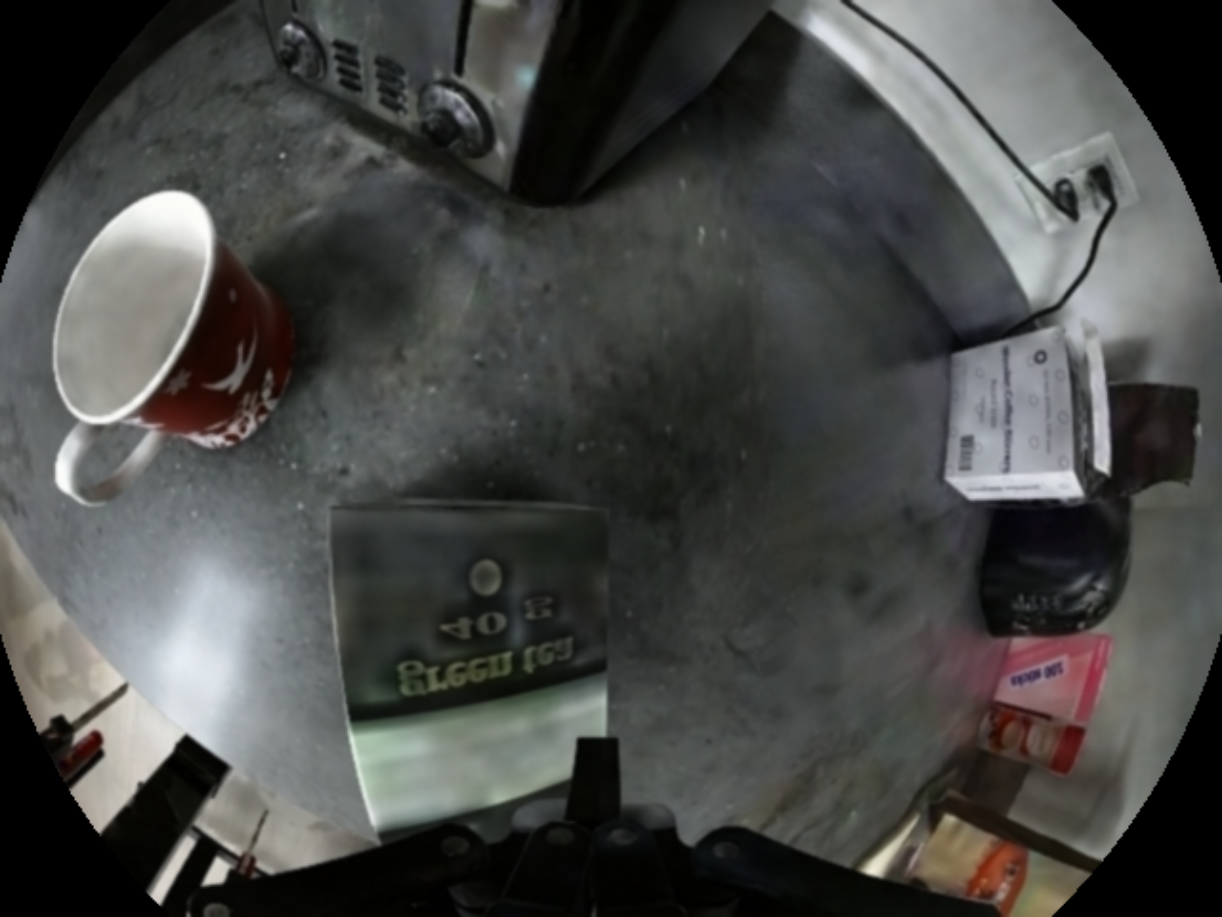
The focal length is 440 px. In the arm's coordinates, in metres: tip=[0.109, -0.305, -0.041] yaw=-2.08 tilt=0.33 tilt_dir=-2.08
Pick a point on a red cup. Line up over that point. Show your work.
Red cup: pixel (180, 304)
Going straight down, the gripper lands at: (576, 726)
Gap right in the image ≈ -0.203 m
Gap up in the image ≈ 0.169 m
Image right, in the arm's axes = (cos(yaw), sin(yaw)) = (cos(-2.08), sin(-2.08)) = (-0.487, -0.873)
Image up, in the arm's axes = (-sin(yaw), cos(yaw)) = (0.873, -0.487)
Move = gap right × image right + gap up × image up = -0.203 × (-0.487, -0.873) + 0.169 × (0.873, -0.487) = (0.246, 0.095) m
New position = tip + move = (0.109, -0.305) + (0.246, 0.095) = (0.355, -0.210) m
Distance to move = √(0.246² + 0.095²) = 0.264 m
Lined up before the move (within 0.02 m)? 0.264 ≥ 0.02, so no
